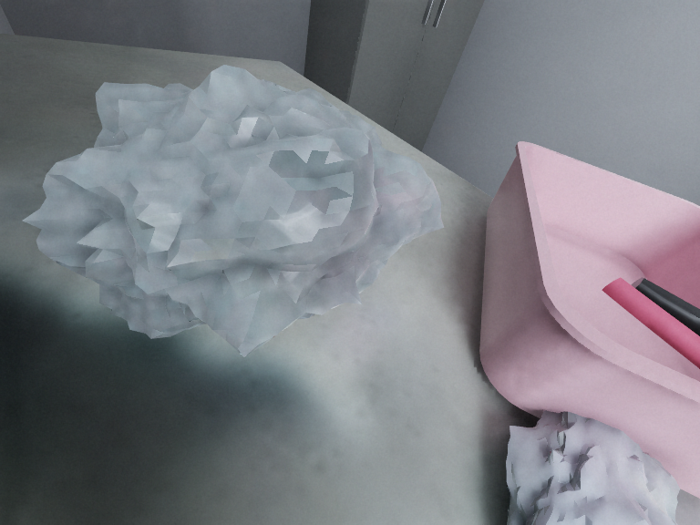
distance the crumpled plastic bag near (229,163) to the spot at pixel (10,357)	12 cm
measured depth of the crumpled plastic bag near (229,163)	7 cm
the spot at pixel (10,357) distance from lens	11 cm
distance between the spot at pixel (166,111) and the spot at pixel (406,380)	15 cm
